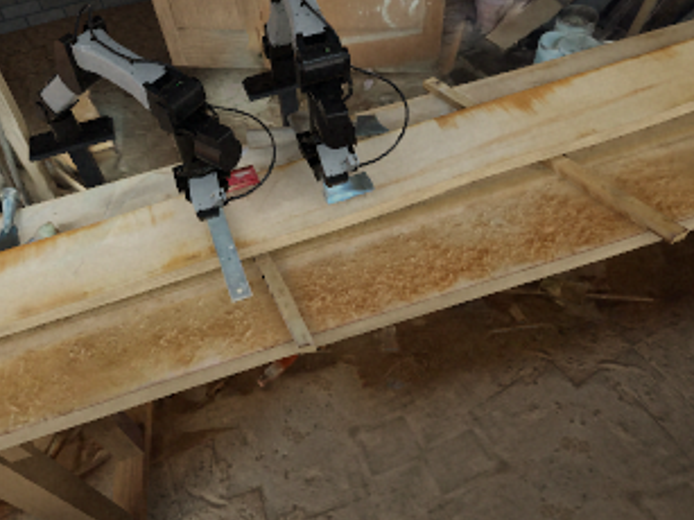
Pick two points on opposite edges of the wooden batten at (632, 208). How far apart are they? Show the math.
True size ≈ 28.5 cm
Edge pixels: (549, 158), (682, 238)
Apparent size = √((682 − 549)² + (238 − 158)²) = 155 px
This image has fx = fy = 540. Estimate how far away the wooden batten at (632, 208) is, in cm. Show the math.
Depth = focal length × true size ÷ apparent size = 540 × 28.5 ÷ 155 = 99.3 cm
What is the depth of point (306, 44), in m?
0.88
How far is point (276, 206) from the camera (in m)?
1.09
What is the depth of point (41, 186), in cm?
232.9
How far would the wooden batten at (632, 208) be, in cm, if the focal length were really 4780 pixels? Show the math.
Depth = focal length × true size ÷ apparent size = 4780 × 28.5 ÷ 155 = 878.9 cm
